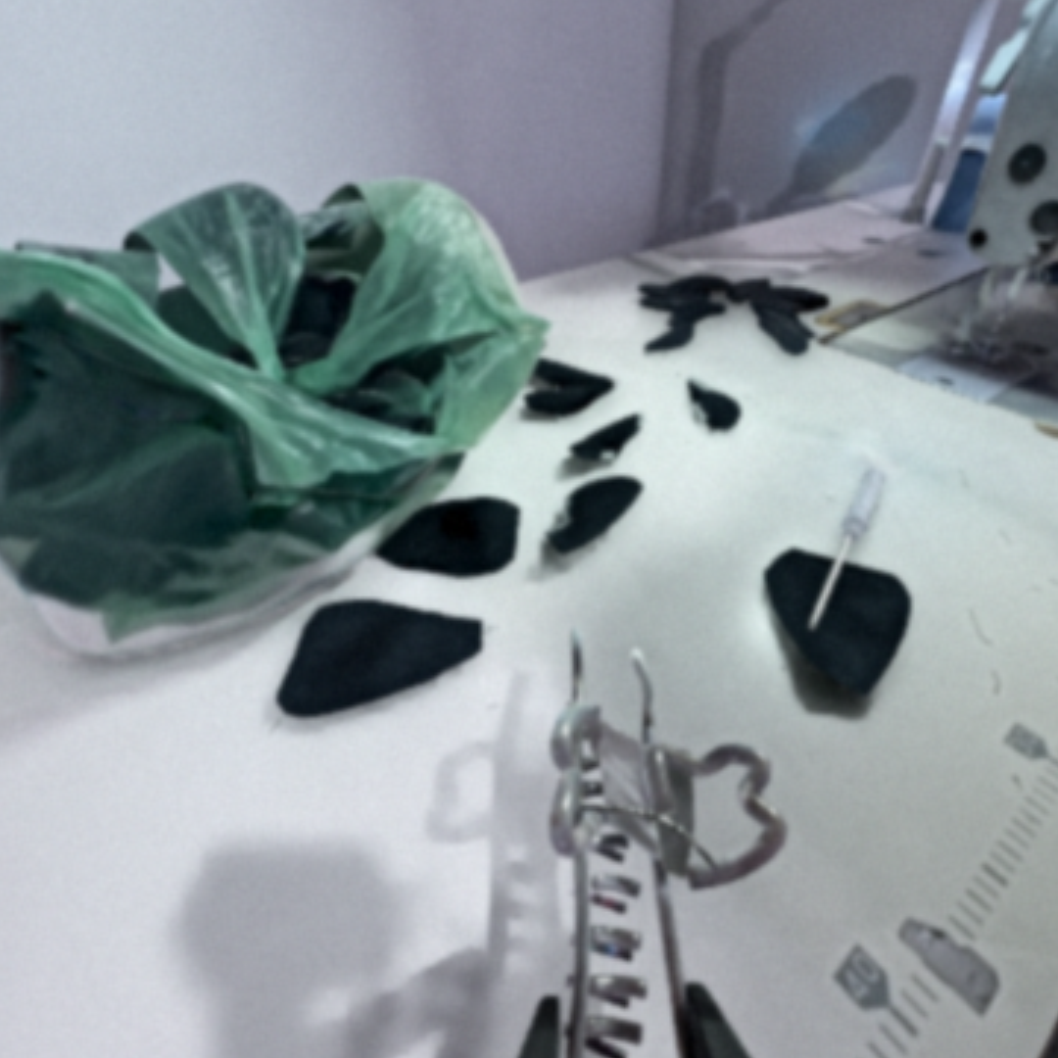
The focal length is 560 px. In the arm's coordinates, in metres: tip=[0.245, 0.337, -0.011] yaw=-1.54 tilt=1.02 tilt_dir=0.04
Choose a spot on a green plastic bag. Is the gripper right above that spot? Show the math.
Green plastic bag: pixel (121, 430)
Going straight down, the gripper lands at: (614, 1046)
Gap right in the picture ≈ -0.165 m
Gap up in the picture ≈ 0.150 m
Picture right, in the arm's axes = (cos(yaw), sin(yaw)) = (cos(-1.54), sin(-1.54)) = (0.031, -1.000)
Picture up, in the arm's axes = (-sin(yaw), cos(yaw)) = (1.000, 0.031)
Move = gap right × picture right + gap up × picture up = -0.165 × (0.031, -1.000) + 0.150 × (1.000, 0.031) = (0.145, 0.170) m
Goal = tip + move = (0.245, 0.337) + (0.145, 0.170) = (0.390, 0.507) m
Distance to move = √(0.145² + 0.170²) = 0.223 m
Lined up (within 0.02 m)? 0.223 ≥ 0.02, so no
